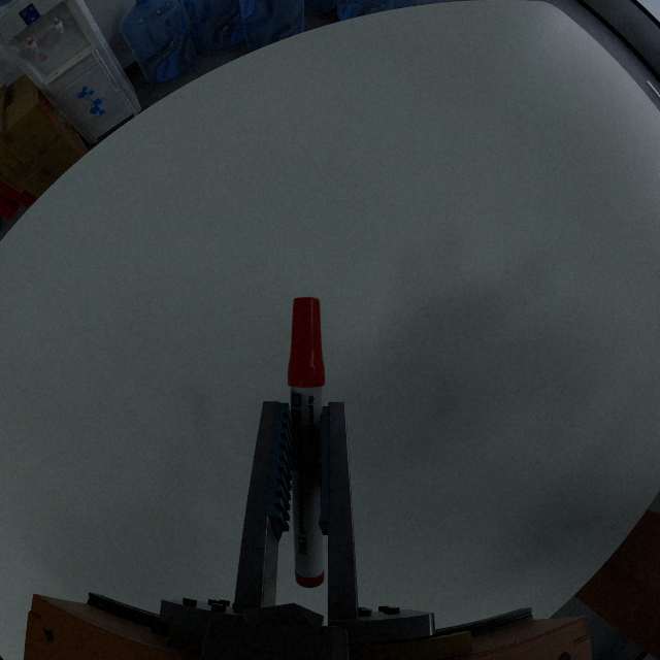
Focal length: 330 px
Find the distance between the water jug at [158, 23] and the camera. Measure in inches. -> Roughly 29 inches from the viewpoint.
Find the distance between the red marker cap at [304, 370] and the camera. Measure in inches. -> Roughly 5 inches from the viewpoint.
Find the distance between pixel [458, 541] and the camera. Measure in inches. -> Roughly 9 inches from the viewpoint.
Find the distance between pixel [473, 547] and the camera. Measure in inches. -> Roughly 9 inches from the viewpoint.
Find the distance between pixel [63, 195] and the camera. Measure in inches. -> Roughly 9 inches from the viewpoint.
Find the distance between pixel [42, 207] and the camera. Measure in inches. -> Roughly 9 inches from the viewpoint.
